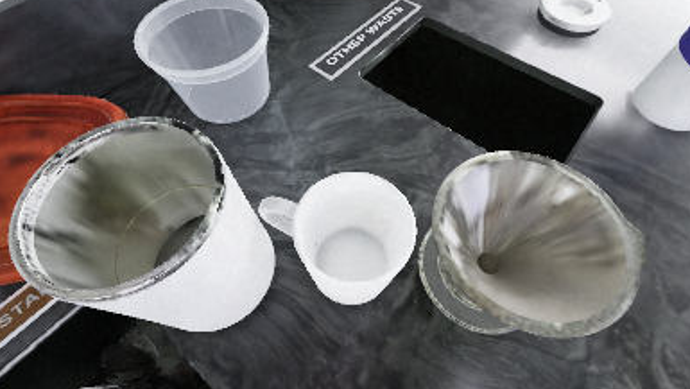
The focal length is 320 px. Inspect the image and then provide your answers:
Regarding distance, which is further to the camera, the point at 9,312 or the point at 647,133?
the point at 647,133

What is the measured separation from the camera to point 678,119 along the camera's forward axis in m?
0.31

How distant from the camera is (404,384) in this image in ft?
0.73

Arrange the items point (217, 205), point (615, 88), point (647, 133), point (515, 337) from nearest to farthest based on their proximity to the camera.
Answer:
point (217, 205) → point (515, 337) → point (647, 133) → point (615, 88)

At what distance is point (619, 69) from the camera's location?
1.211 feet

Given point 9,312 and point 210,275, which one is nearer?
point 210,275

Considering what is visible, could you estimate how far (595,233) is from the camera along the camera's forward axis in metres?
0.20

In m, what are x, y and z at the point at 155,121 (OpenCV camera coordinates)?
(-0.099, -0.038, 0.164)

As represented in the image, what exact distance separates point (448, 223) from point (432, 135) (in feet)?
0.49

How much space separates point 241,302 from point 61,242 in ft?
0.33

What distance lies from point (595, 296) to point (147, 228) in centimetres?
28.3

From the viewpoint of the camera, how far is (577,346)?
9.25 inches

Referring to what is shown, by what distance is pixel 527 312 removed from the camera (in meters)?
0.17

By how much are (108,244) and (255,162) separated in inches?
5.53

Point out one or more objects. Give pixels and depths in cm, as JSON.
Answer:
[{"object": "clear plastic tub", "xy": [217, 42], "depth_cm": 34.4}, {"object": "white mug", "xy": [362, 235], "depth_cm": 26.6}, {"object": "white cup", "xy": [99, 221], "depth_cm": 18.6}, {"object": "white round lid", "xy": [560, 2], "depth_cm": 40.1}, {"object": "funnel", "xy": [583, 278], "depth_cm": 19.0}]

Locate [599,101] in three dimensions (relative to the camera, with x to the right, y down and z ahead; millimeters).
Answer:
(275, -101, 351)

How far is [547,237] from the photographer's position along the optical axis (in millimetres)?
218

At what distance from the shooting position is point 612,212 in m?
0.19
